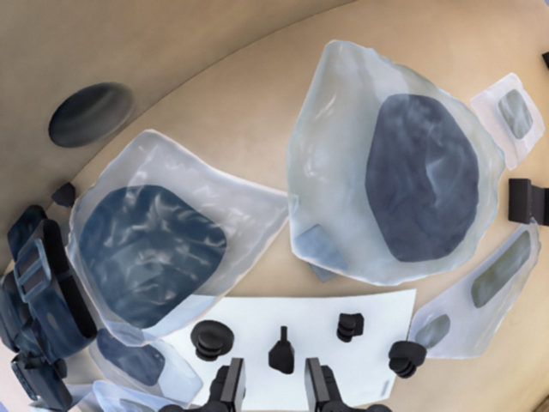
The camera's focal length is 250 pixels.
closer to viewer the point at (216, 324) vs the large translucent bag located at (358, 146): The large translucent bag located at (358, 146).
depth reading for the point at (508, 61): 12.6 cm.
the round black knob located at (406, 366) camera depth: 12.1 cm.
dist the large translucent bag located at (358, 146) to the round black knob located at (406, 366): 14.1 cm.
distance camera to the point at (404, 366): 12.1 cm.
